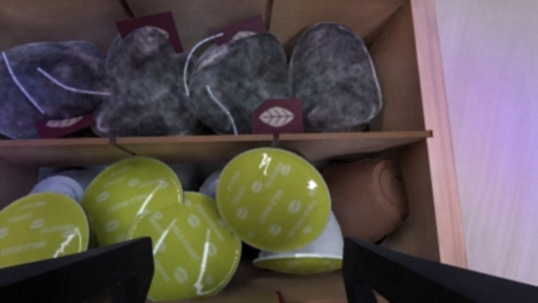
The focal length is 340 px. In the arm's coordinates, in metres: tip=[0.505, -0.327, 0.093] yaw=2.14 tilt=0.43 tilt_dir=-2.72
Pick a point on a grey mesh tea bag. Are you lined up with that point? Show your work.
Grey mesh tea bag: pixel (221, 97)
Where the gripper would land: (247, 241)
Offset right in the image ≈ -0.013 m
Offset up in the image ≈ 0.067 m
Image right, in the arm's axes = (cos(yaw), sin(yaw)) = (cos(2.14), sin(2.14)) = (-0.539, 0.842)
Image up, in the arm's axes = (-sin(yaw), cos(yaw)) = (-0.842, -0.539)
Move = offset right · image right + offset up · image up = -0.013 · (-0.539, 0.842) + 0.067 · (-0.842, -0.539) = (-0.049, -0.047) m
New position = tip + move = (0.505, -0.327) + (-0.049, -0.047) = (0.456, -0.374) m
Distance to move = √((-0.049)² + (-0.047)²) = 0.068 m
Lined up (within 0.02 m)? 0.068 ≥ 0.02, so no
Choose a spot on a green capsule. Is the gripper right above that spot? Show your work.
Green capsule: pixel (272, 192)
Where the gripper would land: (247, 241)
Offset right in the image ≈ 0.011 m
Offset up in the image ≈ 0.023 m
Image right, in the arm's axes = (cos(yaw), sin(yaw)) = (cos(2.14), sin(2.14)) = (-0.539, 0.842)
Image up, in the arm's axes = (-sin(yaw), cos(yaw)) = (-0.842, -0.539)
Move = offset right · image right + offset up · image up = 0.011 · (-0.539, 0.842) + 0.023 · (-0.842, -0.539) = (-0.025, -0.003) m
New position = tip + move = (0.505, -0.327) + (-0.025, -0.003) = (0.480, -0.330) m
Distance to move = √((-0.025)² + (-0.003)²) = 0.025 m
Lined up (within 0.02 m)? 0.025 ≥ 0.02, so no
